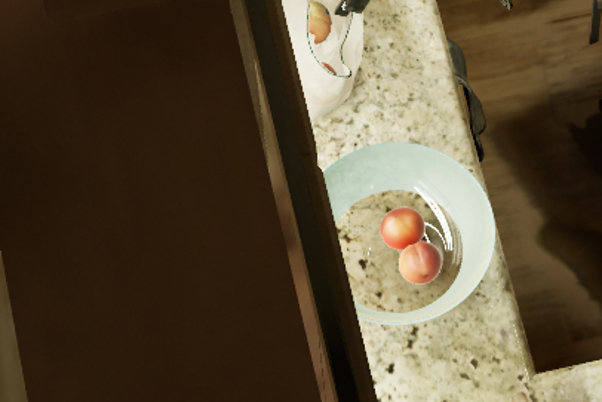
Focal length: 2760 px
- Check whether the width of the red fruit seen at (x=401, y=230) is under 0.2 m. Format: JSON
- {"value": true}
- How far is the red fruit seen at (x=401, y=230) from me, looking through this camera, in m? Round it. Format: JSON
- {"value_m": 4.1}
